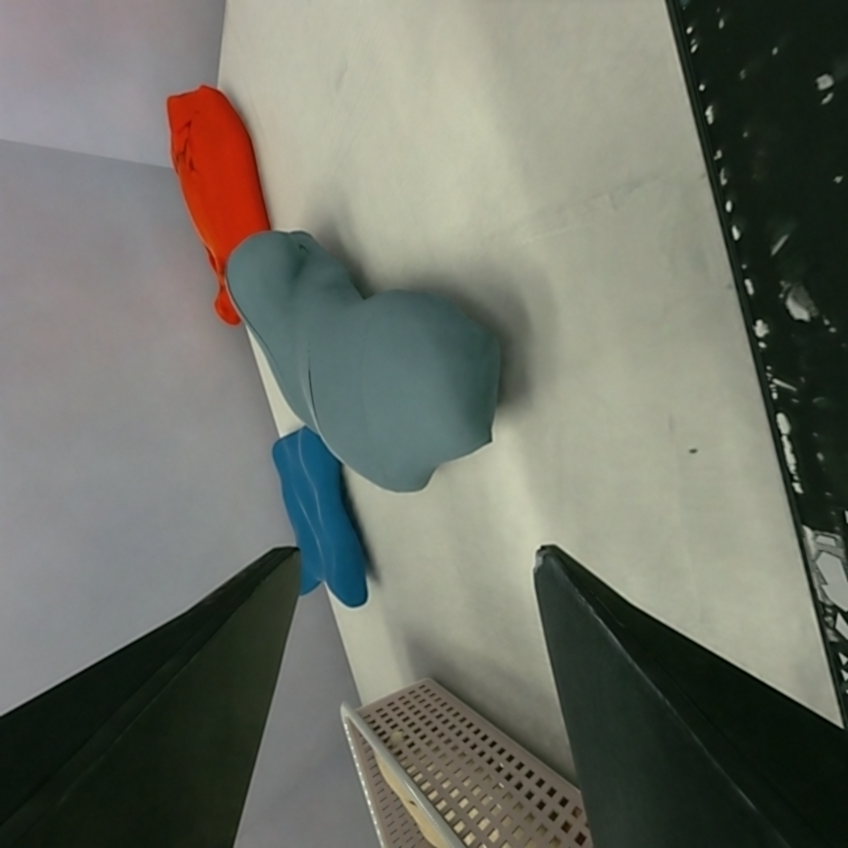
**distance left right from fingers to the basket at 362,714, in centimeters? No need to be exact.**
7 cm left

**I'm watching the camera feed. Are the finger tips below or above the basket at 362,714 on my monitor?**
Above

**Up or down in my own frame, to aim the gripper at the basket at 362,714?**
Down

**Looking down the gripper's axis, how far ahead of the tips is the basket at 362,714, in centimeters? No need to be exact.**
About 27 cm

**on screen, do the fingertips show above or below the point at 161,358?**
Below

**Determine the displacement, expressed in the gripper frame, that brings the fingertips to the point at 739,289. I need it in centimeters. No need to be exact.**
13 cm right, 10 cm up and 6 cm forward

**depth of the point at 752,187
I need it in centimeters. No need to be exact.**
About 12 cm

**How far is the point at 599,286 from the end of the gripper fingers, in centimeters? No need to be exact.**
About 17 cm

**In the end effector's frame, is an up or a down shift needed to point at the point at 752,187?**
Up

